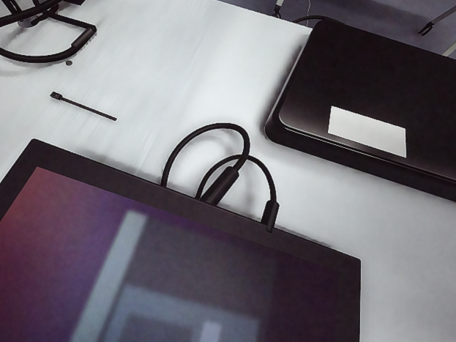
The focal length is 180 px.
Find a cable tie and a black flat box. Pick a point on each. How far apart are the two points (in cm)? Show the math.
Cable tie: at (59, 95), depth ≈ 14.3 cm
Black flat box: at (412, 140), depth ≈ 12.5 cm
Difference across the image ≈ 25.7 cm
Depth difference = 14.3 − 12.5 = 1.8 cm
Total distance = √(difference across the image² + depth difference²) = √(25.7² + 1.8²) = 25.8 cm
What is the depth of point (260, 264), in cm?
8.7
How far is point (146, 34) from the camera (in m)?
0.174
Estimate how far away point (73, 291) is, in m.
0.066
